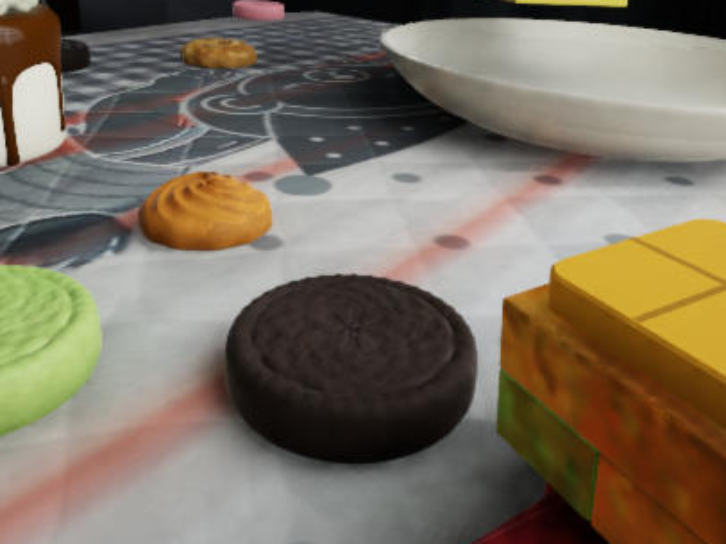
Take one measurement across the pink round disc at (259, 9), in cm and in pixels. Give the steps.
Real span ≈ 3.9 cm
Edge pixels: (232, 9), (284, 9)
Span in pixels = 284 - 232 = 52 px
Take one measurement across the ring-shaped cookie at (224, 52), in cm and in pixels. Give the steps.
Real span ≈ 3.8 cm
Edge pixels: (181, 52), (255, 52)
Span in pixels = 255 - 181 = 74 px
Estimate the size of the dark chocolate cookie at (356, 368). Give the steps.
Real span ≈ 4.0 cm
Edge pixels: (225, 368), (477, 368)
Span in pixels = 477 - 225 = 252 px
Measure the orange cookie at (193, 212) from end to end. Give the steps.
Real span ≈ 3.2 cm
Edge pixels: (138, 212), (271, 212)
Span in pixels = 271 - 138 = 133 px
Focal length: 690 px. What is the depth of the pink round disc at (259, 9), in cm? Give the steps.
Distance from the camera = focal length × real span / span in pixels = 690 × 3.9 / 52 = 51.8 cm
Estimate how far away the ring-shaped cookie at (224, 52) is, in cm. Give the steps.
Distance from the camera = focal length × real span / span in pixels = 690 × 3.8 / 74 = 35.4 cm
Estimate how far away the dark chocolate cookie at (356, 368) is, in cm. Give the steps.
Distance from the camera = focal length × real span / span in pixels = 690 × 4.0 / 252 = 11.0 cm
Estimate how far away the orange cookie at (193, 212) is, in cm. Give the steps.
Distance from the camera = focal length × real span / span in pixels = 690 × 3.2 / 133 = 16.6 cm
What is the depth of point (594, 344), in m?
0.069
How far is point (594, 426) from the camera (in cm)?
6.8
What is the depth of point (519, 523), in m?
0.078
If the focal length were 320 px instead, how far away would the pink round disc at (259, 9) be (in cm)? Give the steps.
Distance from the camera = focal length × real span / span in pixels = 320 × 3.9 / 52 = 24.0 cm
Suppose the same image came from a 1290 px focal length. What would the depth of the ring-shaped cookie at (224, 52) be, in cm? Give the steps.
Distance from the camera = focal length × real span / span in pixels = 1290 × 3.8 / 74 = 66.2 cm
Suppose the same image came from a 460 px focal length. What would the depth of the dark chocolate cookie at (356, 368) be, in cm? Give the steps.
Distance from the camera = focal length × real span / span in pixels = 460 × 4.0 / 252 = 7.3 cm
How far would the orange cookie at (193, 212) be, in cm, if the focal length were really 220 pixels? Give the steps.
Distance from the camera = focal length × real span / span in pixels = 220 × 3.2 / 133 = 5.3 cm
